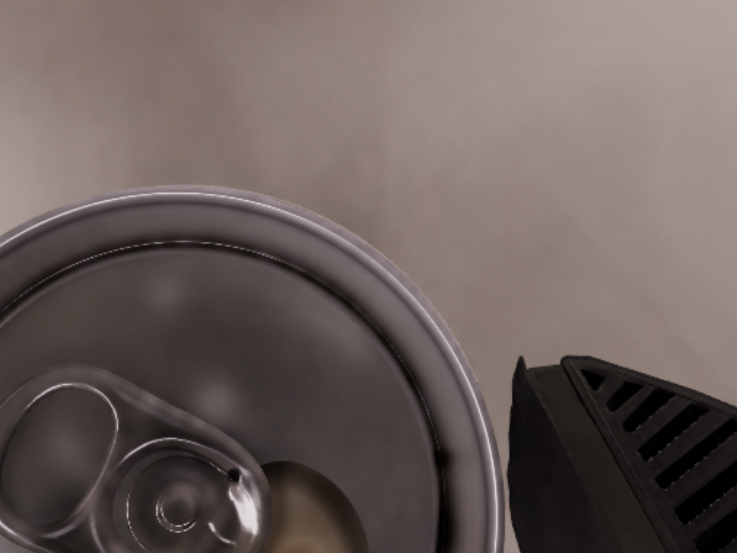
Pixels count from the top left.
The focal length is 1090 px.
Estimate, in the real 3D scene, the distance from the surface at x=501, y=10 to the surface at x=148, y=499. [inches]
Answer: 7.6 in
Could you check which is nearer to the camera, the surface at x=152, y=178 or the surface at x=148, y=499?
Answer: the surface at x=148, y=499
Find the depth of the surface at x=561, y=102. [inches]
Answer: 10.1 in
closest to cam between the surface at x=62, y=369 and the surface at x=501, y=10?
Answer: the surface at x=62, y=369
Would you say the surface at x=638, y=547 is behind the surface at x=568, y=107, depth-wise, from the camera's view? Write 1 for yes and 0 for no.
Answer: 0
